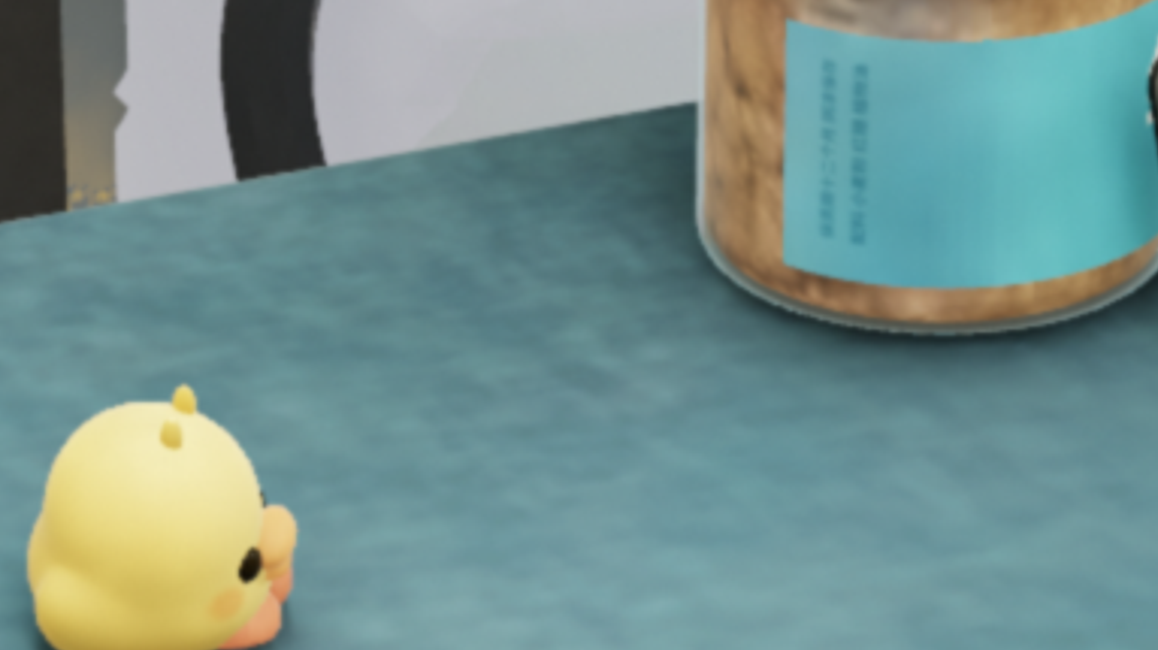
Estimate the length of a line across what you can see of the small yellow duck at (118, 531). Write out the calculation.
Actual size ≈ 3.2 cm
Edge pixels: (30, 545), (279, 508)
Size in pixels = √((279 - 30)² + (545 - 508)²) = 252 px
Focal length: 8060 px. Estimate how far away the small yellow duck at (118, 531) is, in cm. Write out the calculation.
Distance from the camera = focal length · actual size / size in pixels = 8060 · 3.2 / 252 = 102.3 cm
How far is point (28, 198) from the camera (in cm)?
132.4
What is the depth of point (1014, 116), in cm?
109.0
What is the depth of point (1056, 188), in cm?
109.8
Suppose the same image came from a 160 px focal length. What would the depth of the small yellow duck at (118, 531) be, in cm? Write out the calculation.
Distance from the camera = focal length · actual size / size in pixels = 160 · 3.2 / 252 = 2.0 cm
